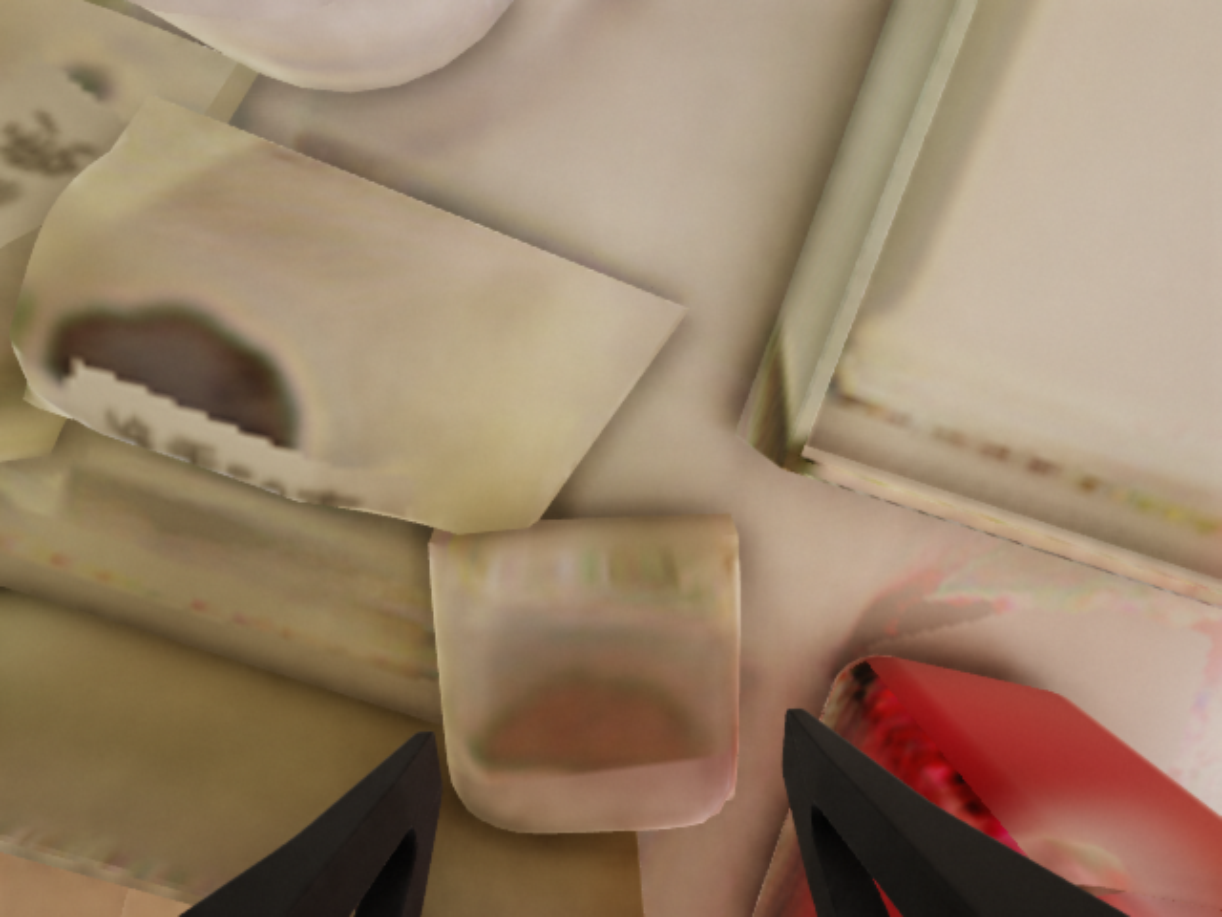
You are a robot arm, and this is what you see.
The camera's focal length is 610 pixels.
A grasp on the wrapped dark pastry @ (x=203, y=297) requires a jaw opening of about 7.0 centimetres.
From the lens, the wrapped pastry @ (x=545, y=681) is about 13.3 centimetres away.
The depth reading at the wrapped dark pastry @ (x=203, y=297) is 11.7 centimetres.
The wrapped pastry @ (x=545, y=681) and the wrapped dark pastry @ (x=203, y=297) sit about 10.3 centimetres from each other.
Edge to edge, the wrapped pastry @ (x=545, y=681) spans 6.8 centimetres.
